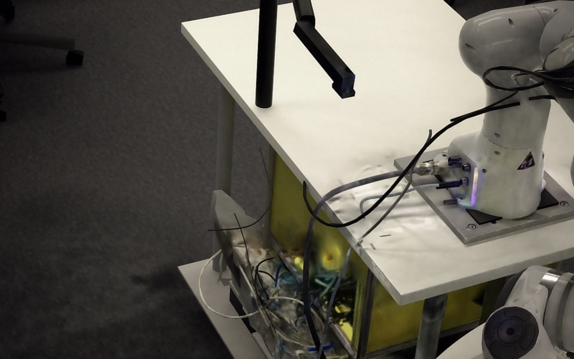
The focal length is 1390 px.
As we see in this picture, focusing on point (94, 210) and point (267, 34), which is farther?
point (94, 210)

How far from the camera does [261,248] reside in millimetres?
2952

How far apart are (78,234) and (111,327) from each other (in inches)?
14.90

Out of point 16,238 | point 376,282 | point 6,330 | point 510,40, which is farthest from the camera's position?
point 16,238

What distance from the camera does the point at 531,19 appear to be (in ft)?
7.496

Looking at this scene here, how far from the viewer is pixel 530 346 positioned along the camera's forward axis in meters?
1.683

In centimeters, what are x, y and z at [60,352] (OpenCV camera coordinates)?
(-53.2, 40.5, 325.9)

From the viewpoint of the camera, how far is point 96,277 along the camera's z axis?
3.485 meters

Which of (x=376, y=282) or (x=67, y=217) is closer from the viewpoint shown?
(x=376, y=282)

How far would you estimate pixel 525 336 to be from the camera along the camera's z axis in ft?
5.536

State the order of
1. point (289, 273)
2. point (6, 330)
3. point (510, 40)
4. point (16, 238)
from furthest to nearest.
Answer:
1. point (16, 238)
2. point (6, 330)
3. point (289, 273)
4. point (510, 40)

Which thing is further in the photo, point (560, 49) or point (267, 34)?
point (267, 34)

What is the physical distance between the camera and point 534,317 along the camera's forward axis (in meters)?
1.700

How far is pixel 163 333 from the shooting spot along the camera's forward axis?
3.329m

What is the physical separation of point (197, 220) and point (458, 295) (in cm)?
118.0

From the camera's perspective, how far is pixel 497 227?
2.458 metres

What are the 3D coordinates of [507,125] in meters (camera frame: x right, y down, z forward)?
(0.378, -0.092, 2.382)

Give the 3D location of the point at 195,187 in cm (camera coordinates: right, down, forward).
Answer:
(-25.1, 2.2, 381.9)

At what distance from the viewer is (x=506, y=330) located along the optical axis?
1702mm

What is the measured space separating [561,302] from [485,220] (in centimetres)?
73.5

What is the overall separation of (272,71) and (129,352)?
90.6 cm

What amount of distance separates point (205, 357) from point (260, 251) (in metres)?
0.445

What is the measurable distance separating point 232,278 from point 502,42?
0.941 m
